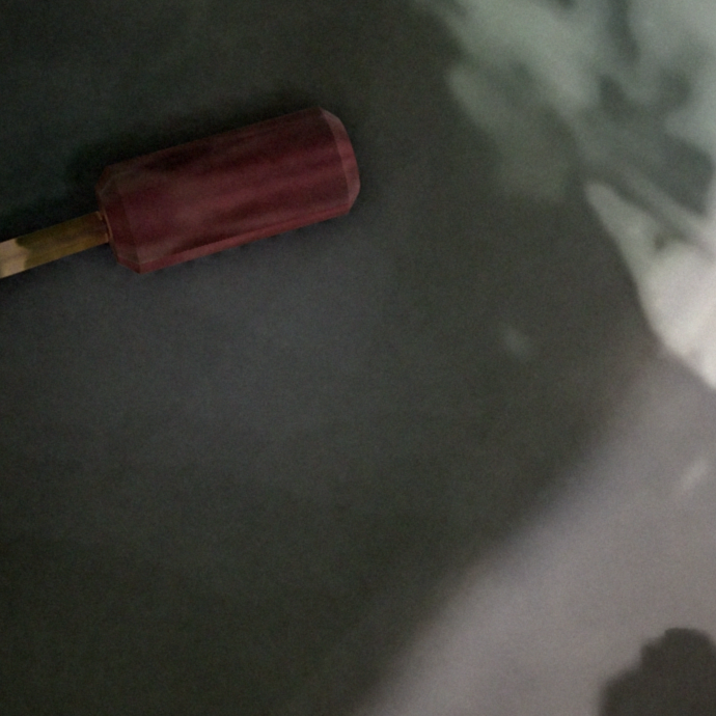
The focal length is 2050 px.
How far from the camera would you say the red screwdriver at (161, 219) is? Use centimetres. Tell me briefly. Roughly 37 cm from the viewpoint.
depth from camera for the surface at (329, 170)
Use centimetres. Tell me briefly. It's 37 cm away.
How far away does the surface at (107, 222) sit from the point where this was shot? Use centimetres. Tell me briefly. About 37 cm from the camera.
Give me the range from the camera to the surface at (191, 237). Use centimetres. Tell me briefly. The depth is 37 cm.
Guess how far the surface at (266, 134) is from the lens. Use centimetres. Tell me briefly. Roughly 37 cm.
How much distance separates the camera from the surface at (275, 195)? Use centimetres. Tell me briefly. That's 37 cm.
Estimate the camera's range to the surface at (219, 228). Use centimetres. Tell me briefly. About 37 cm from the camera.
